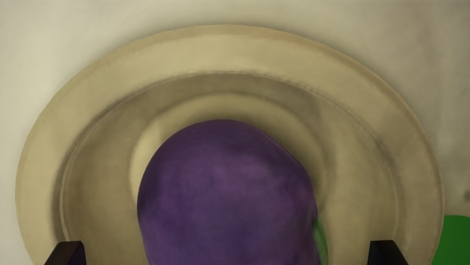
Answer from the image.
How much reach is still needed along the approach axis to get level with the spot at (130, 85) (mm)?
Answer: approximately 9 millimetres
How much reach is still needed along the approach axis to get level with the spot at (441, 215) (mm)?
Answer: approximately 11 millimetres
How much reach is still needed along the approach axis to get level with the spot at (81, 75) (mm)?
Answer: approximately 11 millimetres
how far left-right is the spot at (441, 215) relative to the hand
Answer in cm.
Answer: right 8 centimetres
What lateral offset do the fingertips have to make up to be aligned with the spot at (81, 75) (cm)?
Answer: left 5 centimetres
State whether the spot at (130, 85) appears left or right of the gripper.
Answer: left
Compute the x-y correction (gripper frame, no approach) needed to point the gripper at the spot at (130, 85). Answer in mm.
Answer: left 31 millimetres / up 50 millimetres
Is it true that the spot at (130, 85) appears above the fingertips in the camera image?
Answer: yes
